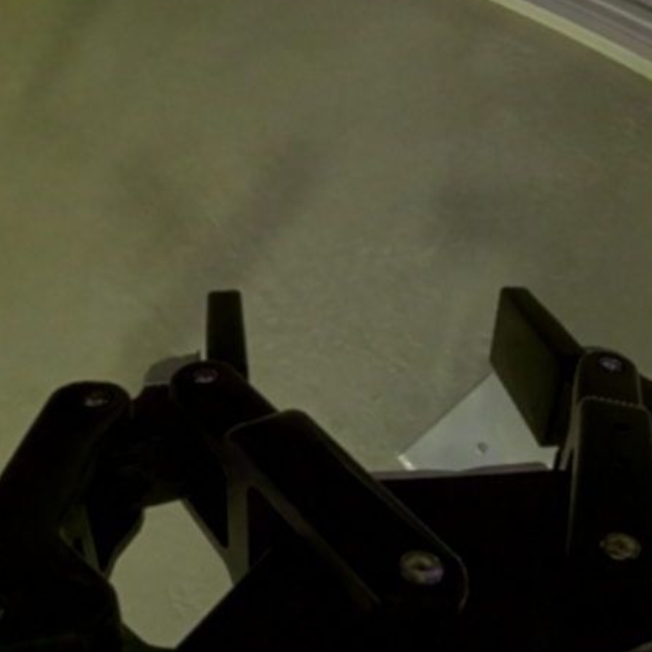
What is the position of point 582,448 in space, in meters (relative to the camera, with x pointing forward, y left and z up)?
(0.098, -0.037, -0.017)

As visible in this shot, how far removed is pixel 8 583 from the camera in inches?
2.90

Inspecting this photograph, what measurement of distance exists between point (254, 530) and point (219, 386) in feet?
0.083

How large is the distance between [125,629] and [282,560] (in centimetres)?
2.1

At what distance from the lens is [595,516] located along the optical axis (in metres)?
0.084

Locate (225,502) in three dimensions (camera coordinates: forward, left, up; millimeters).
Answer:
(124, 18, -31)

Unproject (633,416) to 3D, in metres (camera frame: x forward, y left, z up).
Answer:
(0.105, -0.048, -0.014)

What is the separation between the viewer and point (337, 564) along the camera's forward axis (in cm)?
7.9

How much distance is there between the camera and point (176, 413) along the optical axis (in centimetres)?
11.8

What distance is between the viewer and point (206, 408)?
110 millimetres

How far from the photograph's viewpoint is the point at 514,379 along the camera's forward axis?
0.522ft

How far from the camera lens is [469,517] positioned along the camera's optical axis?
0.306ft

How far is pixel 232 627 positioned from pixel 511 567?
0.035 m

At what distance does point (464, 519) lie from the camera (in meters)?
0.093

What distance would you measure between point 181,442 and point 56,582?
42 millimetres

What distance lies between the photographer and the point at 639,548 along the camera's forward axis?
0.255ft
